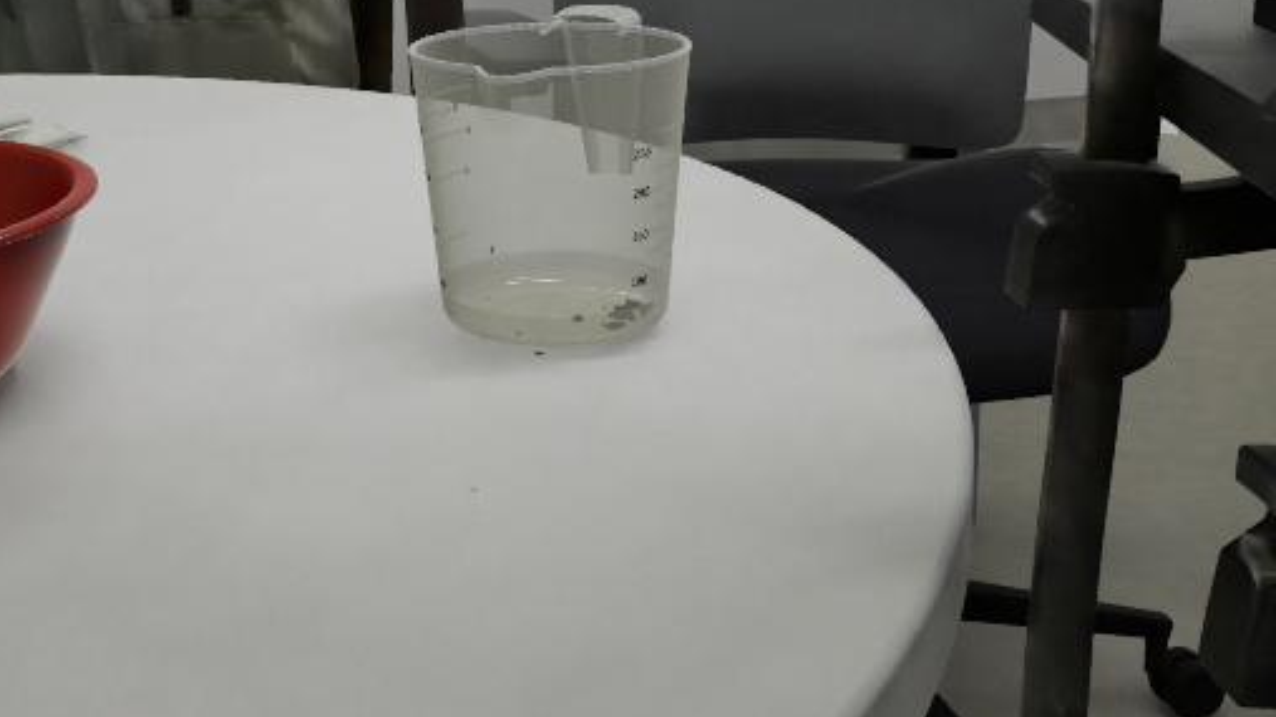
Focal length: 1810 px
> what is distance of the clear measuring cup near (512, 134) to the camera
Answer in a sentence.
That's 49.5 centimeters.
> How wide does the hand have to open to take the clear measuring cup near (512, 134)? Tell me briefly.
About 7.3 centimeters across.
